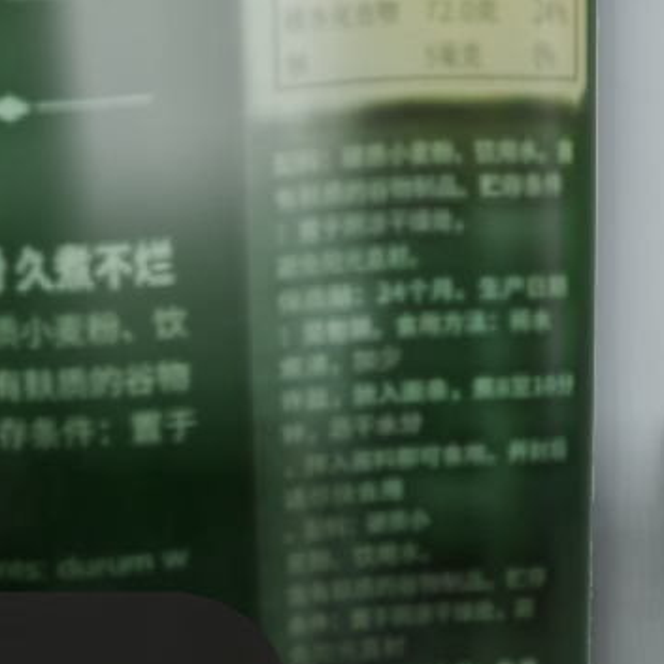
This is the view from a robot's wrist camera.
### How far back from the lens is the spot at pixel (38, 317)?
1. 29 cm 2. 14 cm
2

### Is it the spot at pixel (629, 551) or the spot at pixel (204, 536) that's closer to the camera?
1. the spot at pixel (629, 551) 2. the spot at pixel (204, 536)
2

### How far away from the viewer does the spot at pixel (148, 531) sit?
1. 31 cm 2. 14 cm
2

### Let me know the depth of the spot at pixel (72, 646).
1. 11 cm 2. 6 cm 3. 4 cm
2

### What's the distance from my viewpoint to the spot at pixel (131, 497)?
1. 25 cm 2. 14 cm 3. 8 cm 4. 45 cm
2

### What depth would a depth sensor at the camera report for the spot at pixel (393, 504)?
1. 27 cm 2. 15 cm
2

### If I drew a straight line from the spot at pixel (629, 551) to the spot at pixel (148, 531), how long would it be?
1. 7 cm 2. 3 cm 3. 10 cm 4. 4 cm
1

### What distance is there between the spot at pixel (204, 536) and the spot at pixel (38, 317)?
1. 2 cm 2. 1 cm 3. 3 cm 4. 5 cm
3

